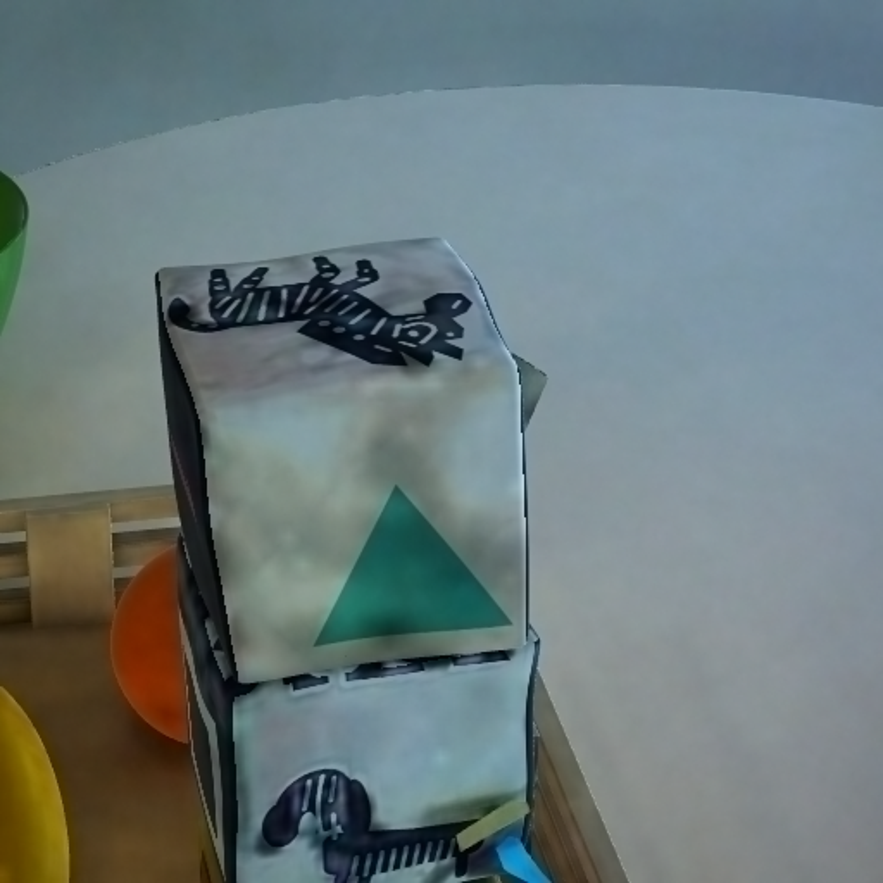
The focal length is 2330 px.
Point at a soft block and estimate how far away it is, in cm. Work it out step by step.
Position in the image: (313, 552)
Endpoints: (338, 248), (388, 660)
Apparent size = sqrt((388 - 338)^2 + (660 - 248)^2) = 415 px
True size: about 10.5 cm
Depth = focal length * true size / apparent size = 2330 * 10.5 / 415 = 59.0 cm
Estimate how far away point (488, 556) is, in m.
0.57
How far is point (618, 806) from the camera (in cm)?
79.5
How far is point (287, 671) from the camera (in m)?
0.58
